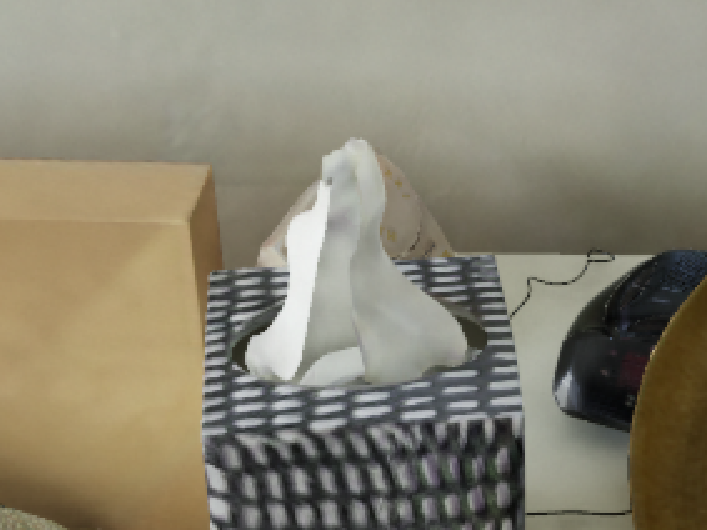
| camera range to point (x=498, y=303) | 85.8 centimeters |
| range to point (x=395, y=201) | 109.0 centimeters |
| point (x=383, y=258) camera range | 81.7 centimeters |
